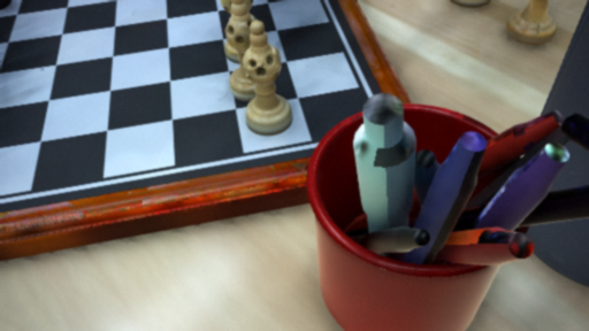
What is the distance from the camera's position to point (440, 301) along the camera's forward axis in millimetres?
190

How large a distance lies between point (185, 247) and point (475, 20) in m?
0.290

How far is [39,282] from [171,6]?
238 millimetres

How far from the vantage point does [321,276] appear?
0.234 m

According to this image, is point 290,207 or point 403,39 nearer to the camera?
point 290,207

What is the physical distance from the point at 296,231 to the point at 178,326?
78 mm

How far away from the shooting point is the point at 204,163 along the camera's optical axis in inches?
11.41

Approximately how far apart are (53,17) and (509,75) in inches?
13.75

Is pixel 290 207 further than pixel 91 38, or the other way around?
pixel 91 38

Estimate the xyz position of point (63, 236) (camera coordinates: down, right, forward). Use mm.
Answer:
(37, -122, 271)

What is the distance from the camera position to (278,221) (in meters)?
0.286

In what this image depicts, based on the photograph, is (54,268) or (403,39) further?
(403,39)

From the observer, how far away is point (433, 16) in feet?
1.360

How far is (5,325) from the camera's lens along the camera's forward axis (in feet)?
0.827

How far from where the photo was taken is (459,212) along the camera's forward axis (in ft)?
0.485

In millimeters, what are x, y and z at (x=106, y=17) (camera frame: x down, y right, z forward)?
(-116, -148, 402)

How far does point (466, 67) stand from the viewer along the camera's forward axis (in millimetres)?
369
